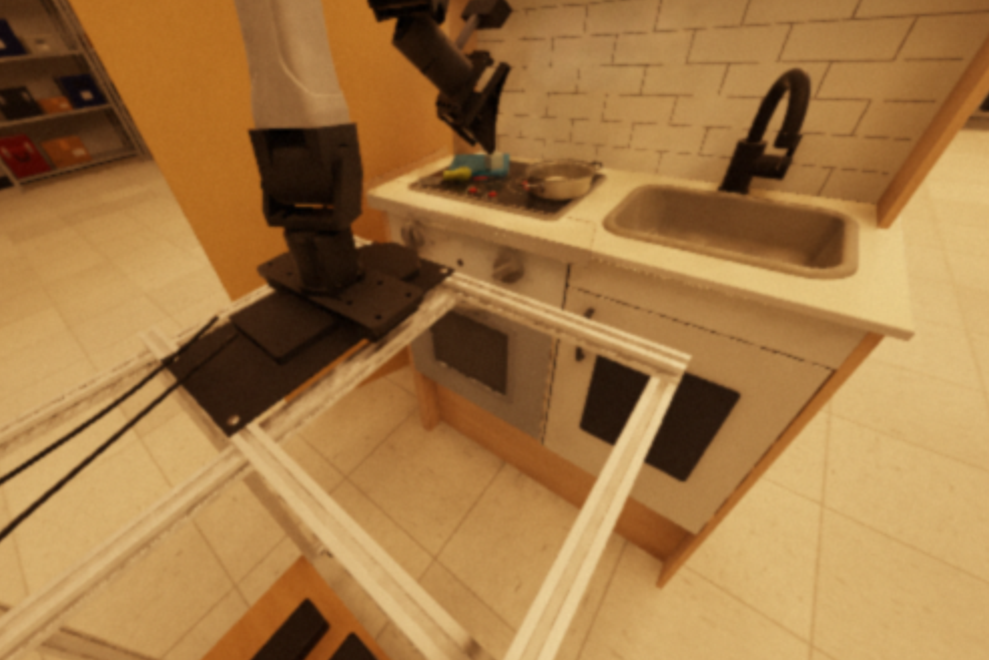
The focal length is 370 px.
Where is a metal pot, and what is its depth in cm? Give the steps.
Position in the image: (566, 185)
Edge pixels: (516, 178), (591, 178)
Apparent size = 591 − 516 = 75 px
Physical size ≈ 10.5 cm
Distance = focal length × physical size / apparent size = 370 × 10.5 / 75 = 51.8 cm
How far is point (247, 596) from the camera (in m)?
0.786
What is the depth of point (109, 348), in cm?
148.9
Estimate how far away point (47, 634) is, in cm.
22.7
